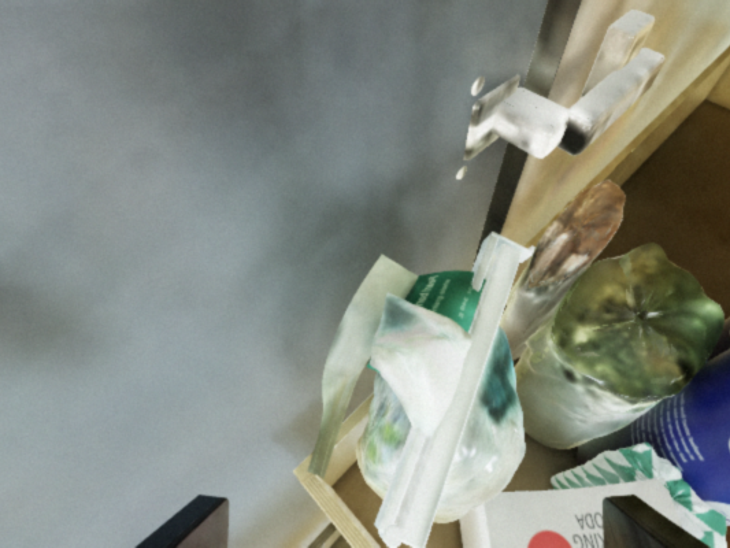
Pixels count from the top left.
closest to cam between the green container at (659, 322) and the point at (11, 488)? The point at (11, 488)
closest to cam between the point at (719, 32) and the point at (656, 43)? The point at (656, 43)
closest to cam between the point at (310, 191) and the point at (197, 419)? The point at (310, 191)
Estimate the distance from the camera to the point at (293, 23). 9.7 centimeters
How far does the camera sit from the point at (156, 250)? 11.2 centimeters
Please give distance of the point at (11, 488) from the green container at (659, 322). 27.0 centimeters
